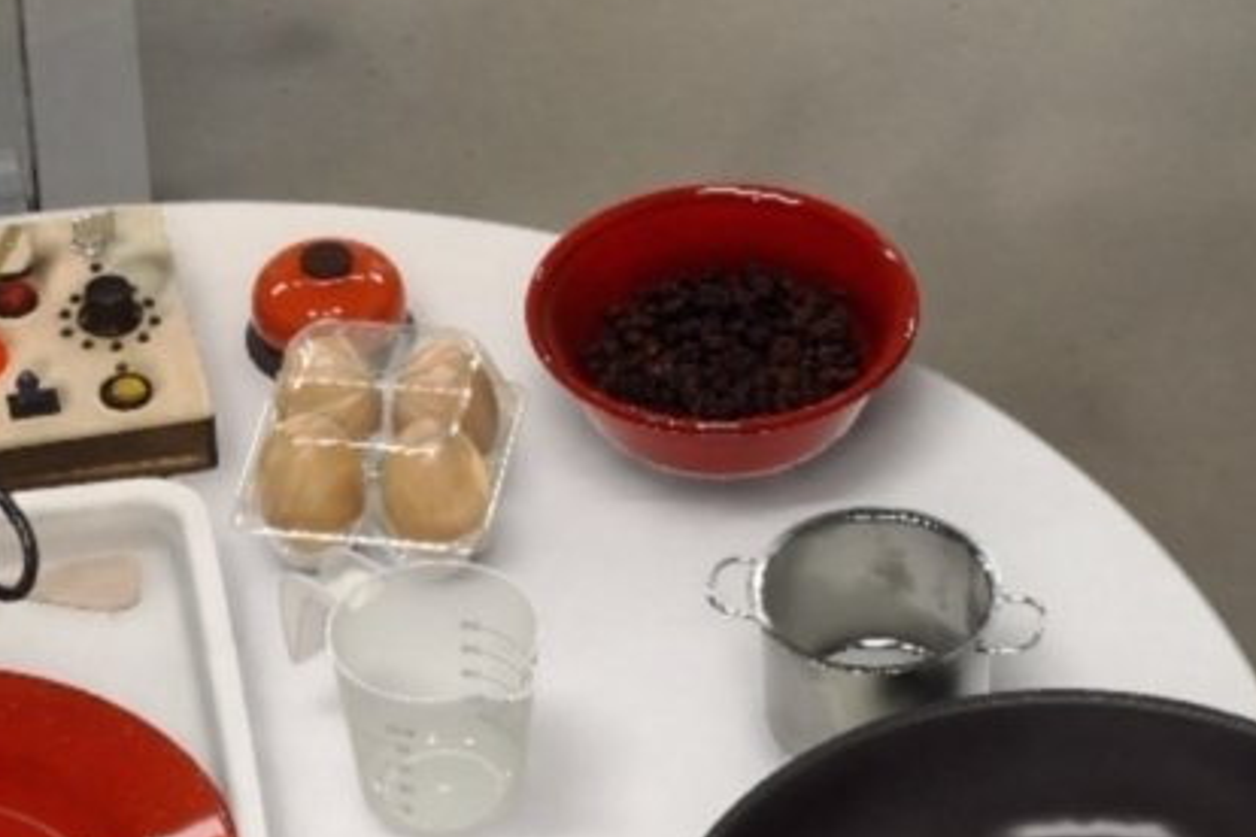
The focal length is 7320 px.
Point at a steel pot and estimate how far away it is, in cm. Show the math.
Position in the image: (911, 595)
Edges: (761, 651), (1000, 571)
Size in the image = √((1000 − 761)² + (651 − 571)²) = 252 px
Actual size ≈ 9.9 cm
Depth = focal length × actual size / size in the image = 7320 × 9.9 / 252 = 287.6 cm
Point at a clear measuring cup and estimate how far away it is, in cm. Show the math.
Position in the image: (423, 632)
Edges: (387, 821), (417, 561)
Size in the image = √((417 − 387)² + (821 − 561)²) = 262 px
Actual size ≈ 10.2 cm
Depth = focal length × actual size / size in the image = 7320 × 10.2 / 262 = 285.0 cm
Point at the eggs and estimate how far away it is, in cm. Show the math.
Position in the image: (362, 426)
Edges: (261, 415), (506, 484)
Size in the image = √((506 − 261)² + (484 − 415)²) = 255 px
Actual size ≈ 10.3 cm
Depth = focal length × actual size / size in the image = 7320 × 10.3 / 255 = 295.7 cm
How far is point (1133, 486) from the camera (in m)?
4.157
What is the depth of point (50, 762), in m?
2.854
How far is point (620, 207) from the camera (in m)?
3.068
